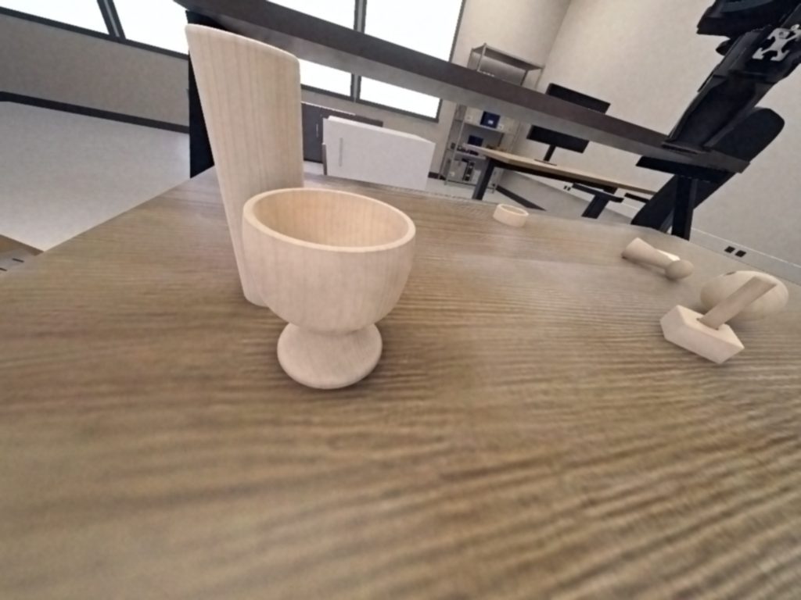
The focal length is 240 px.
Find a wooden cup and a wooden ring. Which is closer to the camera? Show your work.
Wooden cup: at (308, 238), depth ≈ 8.3 cm
Wooden ring: at (506, 216), depth ≈ 30.0 cm
Depths: 8.3 < 30.0
Closer to the camera: wooden cup
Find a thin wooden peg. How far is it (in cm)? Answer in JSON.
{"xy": [752, 293], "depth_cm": 13.6}
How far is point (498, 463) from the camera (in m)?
0.077
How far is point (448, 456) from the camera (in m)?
0.076
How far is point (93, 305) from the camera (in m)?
0.094
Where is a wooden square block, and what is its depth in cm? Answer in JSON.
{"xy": [695, 341], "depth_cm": 15.0}
